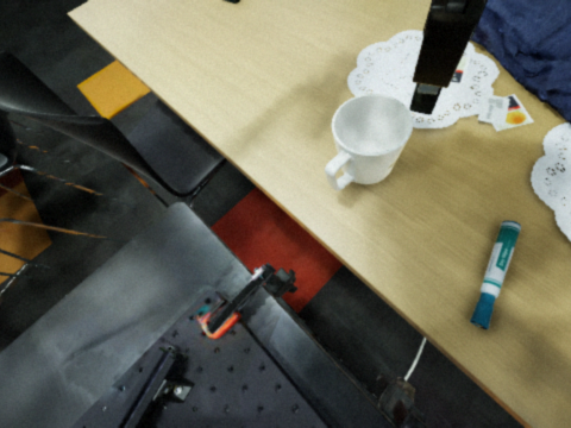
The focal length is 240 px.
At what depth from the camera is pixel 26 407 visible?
1.066ft

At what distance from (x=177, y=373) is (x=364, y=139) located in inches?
15.14

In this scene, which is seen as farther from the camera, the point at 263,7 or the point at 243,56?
the point at 263,7

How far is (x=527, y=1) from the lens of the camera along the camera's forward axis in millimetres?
355

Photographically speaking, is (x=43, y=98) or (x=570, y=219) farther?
(x=43, y=98)

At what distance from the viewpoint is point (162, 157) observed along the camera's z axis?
0.923 m

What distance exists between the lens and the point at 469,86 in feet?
1.208

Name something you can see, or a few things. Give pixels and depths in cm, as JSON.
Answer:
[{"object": "white cup", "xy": [380, 118], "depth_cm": 31.8}, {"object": "sugar packet", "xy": [495, 107], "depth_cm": 33.8}, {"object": "marker", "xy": [495, 275], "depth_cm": 24.5}]

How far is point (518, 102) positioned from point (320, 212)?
13.88 inches

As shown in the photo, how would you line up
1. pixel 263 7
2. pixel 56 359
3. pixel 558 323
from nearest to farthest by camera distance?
pixel 558 323, pixel 56 359, pixel 263 7

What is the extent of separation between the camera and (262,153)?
0.413 m

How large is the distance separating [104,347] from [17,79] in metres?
0.725

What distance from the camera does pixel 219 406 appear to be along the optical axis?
0.262 meters

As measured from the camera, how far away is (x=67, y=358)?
0.338 m

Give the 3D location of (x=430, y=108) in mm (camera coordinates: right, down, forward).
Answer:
(140, -101, 217)

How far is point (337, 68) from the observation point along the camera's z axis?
17.96 inches

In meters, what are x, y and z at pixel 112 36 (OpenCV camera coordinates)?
(-0.440, -0.461, 0.682)

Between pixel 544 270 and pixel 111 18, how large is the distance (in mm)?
1092
